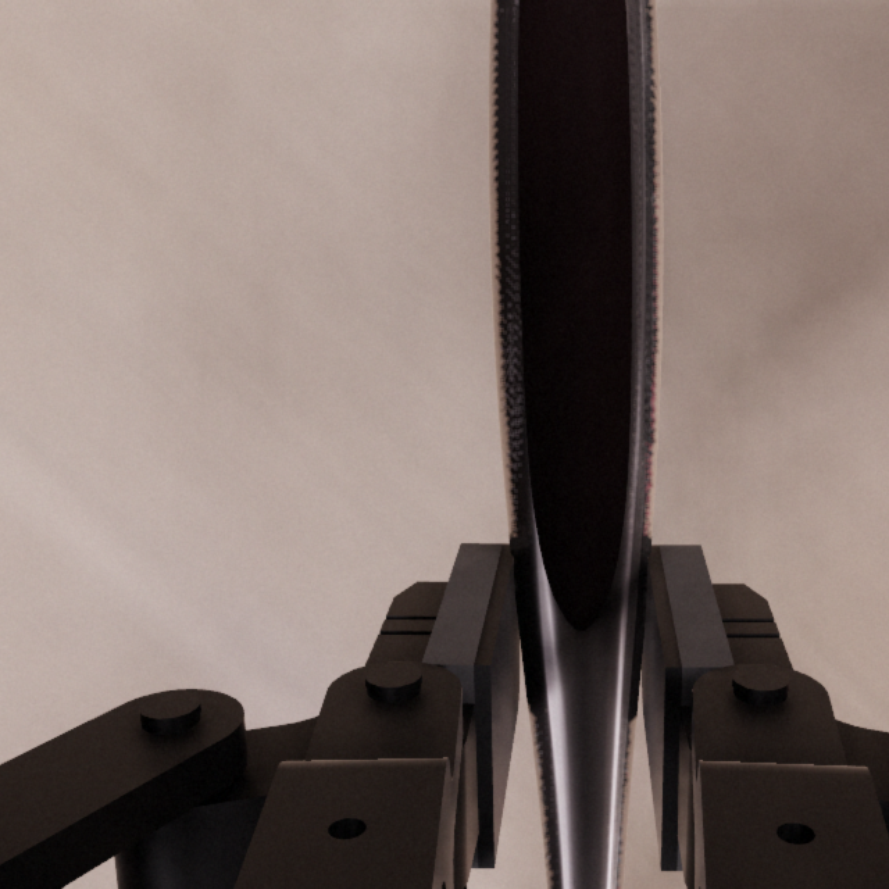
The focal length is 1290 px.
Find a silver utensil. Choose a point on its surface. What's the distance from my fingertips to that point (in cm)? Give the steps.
Where the fingertips would meet: pixel (580, 641), depth ≈ 15.3 cm
Silver utensil: pixel (600, 222), depth ≈ 13.4 cm
Ahead = object depth - fingertip depth = 13.4 - 15.3 = -1.9 cm
Right of the fingertips ≈ 0.2 cm
Down from the fingertips ≈ -4.7 cm
Straight-line distance = √(ahead² + right² + down²) = √((-1.9)² + 0.2² + (-4.7)²) = 5.1 cm
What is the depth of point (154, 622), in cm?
24.0
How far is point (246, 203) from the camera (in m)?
0.22
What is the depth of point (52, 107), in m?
0.21
